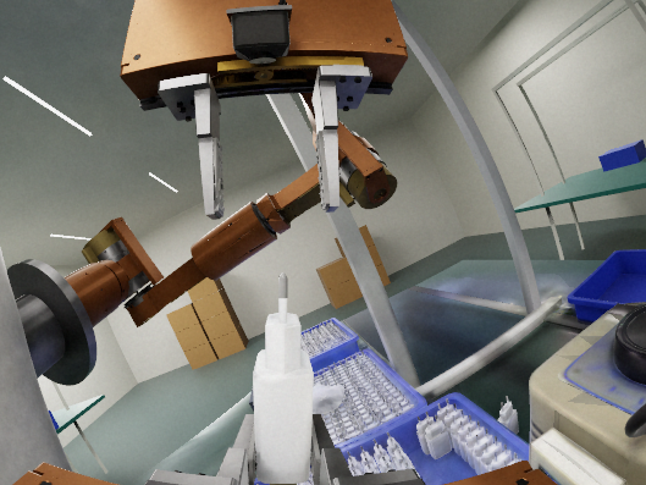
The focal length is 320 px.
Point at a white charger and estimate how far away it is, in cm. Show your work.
Location: (285, 370)
Edges: (253, 378), (313, 378)
Size in the image = 313 - 253 = 60 px
Physical size: about 2.4 cm
Distance = focal length * physical size / size in the image = 320 * 2.4 / 60 = 12.8 cm
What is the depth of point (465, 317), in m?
1.016
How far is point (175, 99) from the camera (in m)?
0.147
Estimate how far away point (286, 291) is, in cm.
12.5
